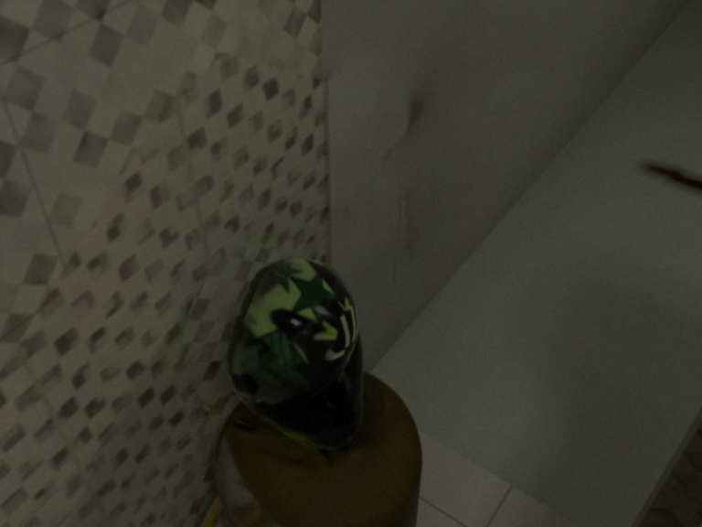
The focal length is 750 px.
**Question:** Calculate the distance from the helmet seen at [294, 317] to the point at [340, 356].
**Answer:** Approximately 10 cm.

**Question:** I'm trying to tell which is farther from the camera, the point at [398, 421] or the point at [340, 356].
**Answer:** The point at [398, 421].

**Question:** Am I right that the point at [414, 456] is closer to the camera than the helmet seen at [294, 317], or not? True or false?
**Answer:** False.

**Question:** distance camera the point at [335, 387]
**Answer:** Approximately 119 cm.

**Question:** Does the gap between the lens and the point at [359, 465] exceed 54 cm? True or false?
**Answer:** True.

